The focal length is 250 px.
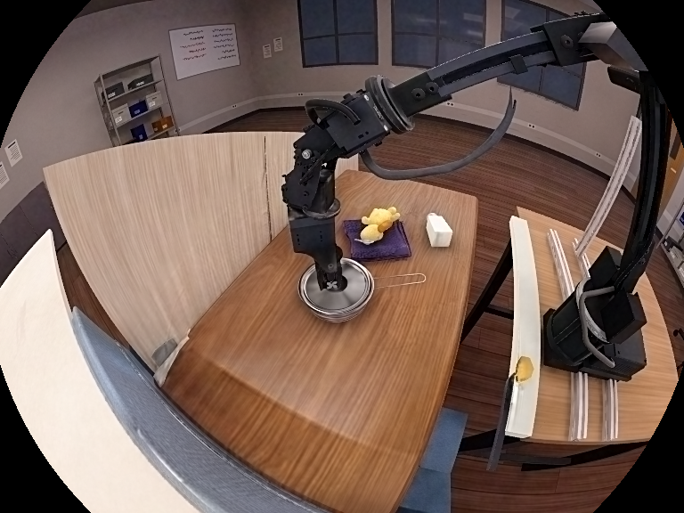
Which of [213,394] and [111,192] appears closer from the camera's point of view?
[111,192]

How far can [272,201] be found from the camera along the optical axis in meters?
0.414

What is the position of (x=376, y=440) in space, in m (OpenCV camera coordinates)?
(0.036, 0.193, 0.208)

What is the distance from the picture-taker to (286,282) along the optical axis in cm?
37.1

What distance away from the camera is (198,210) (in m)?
0.278

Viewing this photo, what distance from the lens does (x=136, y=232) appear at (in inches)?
8.00

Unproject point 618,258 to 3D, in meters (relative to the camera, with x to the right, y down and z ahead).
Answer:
(0.330, 0.003, 0.160)

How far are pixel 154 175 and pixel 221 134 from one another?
10.6cm

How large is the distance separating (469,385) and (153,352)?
103.5cm

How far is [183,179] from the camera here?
0.793 ft

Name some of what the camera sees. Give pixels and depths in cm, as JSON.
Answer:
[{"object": "white bottle", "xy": [437, 236], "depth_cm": 39.7}, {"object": "silver pot", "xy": [332, 315], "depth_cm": 29.0}]

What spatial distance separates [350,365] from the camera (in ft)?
0.899

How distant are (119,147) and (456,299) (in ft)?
1.496

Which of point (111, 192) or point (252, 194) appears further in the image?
point (252, 194)

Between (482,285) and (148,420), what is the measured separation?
1.389 metres

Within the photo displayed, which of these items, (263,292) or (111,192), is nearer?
(111,192)

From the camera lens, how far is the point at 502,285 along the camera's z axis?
3.806ft

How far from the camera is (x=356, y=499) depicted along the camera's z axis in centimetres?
16.0
